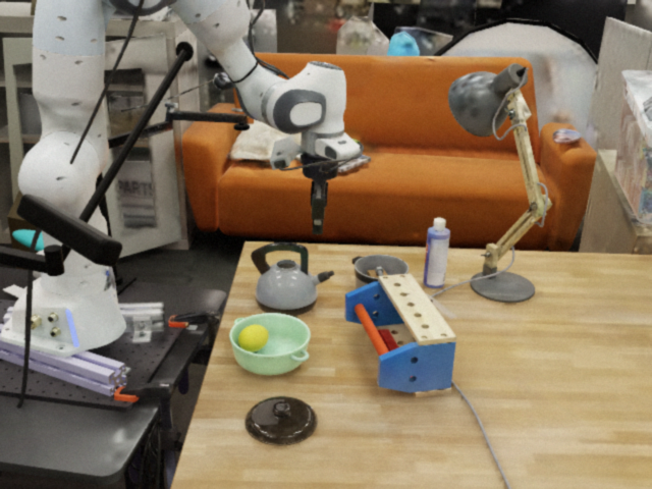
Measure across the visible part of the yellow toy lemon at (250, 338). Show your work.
Physical size ≈ 5.7 cm
Edge pixels: (238, 338), (267, 338)
Size in the image = 267 - 238 = 29 px
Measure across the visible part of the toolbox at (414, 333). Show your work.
Physical size ≈ 13.7 cm
Edge pixels: (377, 353), (444, 319)
Size in the image = sqrt((444 - 377)^2 + (353 - 319)^2) = 75 px
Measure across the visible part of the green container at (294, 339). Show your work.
Physical size ≈ 14.5 cm
Edge pixels: (231, 343), (308, 343)
Size in the image = 308 - 231 = 77 px
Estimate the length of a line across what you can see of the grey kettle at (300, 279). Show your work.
Physical size ≈ 15.2 cm
Edge pixels: (257, 279), (327, 279)
Size in the image = 327 - 257 = 70 px
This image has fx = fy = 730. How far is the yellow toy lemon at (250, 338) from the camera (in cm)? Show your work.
Distance = focal length * physical size / size in the image = 730 * 5.7 / 29 = 143.5 cm
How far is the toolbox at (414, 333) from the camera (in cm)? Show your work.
Distance = focal length * physical size / size in the image = 730 * 13.7 / 75 = 133.3 cm
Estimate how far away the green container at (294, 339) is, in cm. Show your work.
Distance = focal length * physical size / size in the image = 730 * 14.5 / 77 = 137.5 cm
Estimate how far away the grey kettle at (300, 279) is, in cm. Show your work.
Distance = focal length * physical size / size in the image = 730 * 15.2 / 70 = 158.5 cm
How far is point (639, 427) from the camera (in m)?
1.270
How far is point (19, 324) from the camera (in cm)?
134.5
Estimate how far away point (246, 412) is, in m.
1.280
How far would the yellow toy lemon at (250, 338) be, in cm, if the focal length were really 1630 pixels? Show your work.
Distance = focal length * physical size / size in the image = 1630 * 5.7 / 29 = 320.4 cm
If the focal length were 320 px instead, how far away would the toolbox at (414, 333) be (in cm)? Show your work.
Distance = focal length * physical size / size in the image = 320 * 13.7 / 75 = 58.5 cm
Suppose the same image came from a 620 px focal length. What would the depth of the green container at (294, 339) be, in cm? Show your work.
Distance = focal length * physical size / size in the image = 620 * 14.5 / 77 = 116.8 cm
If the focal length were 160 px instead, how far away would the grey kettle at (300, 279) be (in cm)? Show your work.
Distance = focal length * physical size / size in the image = 160 * 15.2 / 70 = 34.7 cm
